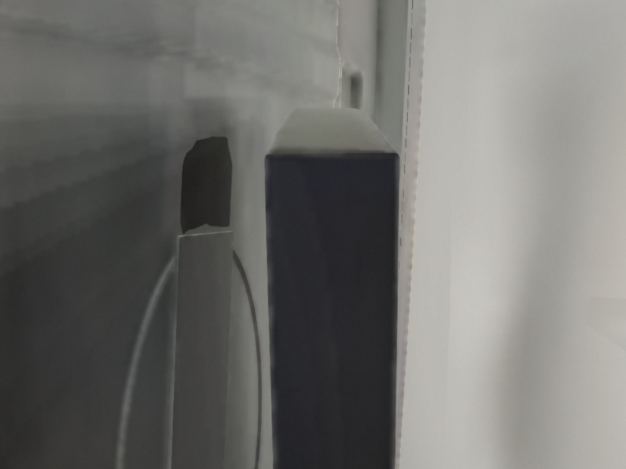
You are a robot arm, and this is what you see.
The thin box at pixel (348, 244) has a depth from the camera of 5 inches.
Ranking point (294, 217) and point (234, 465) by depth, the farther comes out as point (234, 465).
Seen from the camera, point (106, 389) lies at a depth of 7 inches.
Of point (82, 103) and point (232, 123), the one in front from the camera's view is point (82, 103).
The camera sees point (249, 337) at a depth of 9 inches.
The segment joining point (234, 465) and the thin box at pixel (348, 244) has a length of 5 inches.
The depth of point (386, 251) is 5 inches.
